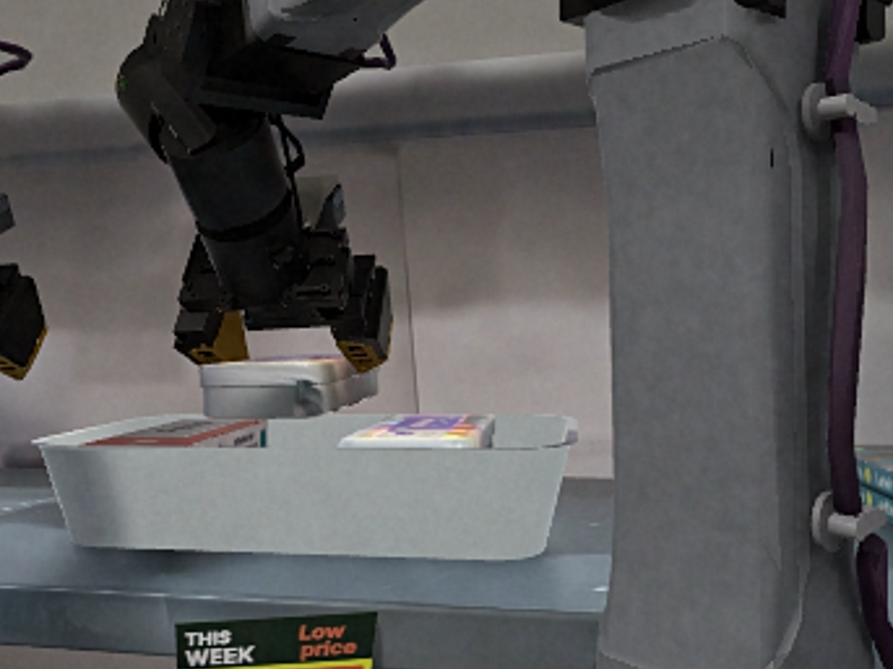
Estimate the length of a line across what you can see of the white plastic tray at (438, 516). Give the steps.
True size ~ 29.4 cm
Edges: (52, 486), (559, 486)
Apparent size = 559 - 52 = 507 px
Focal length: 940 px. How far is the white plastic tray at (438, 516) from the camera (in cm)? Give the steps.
Distance from the camera = focal length * true size / apparent size = 940 * 29.4 / 507 = 54.5 cm
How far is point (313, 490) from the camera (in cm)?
52.0
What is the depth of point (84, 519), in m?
0.557
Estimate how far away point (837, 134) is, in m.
0.233
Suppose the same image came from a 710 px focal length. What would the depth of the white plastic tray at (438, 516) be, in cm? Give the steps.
Distance from the camera = focal length * true size / apparent size = 710 * 29.4 / 507 = 41.2 cm
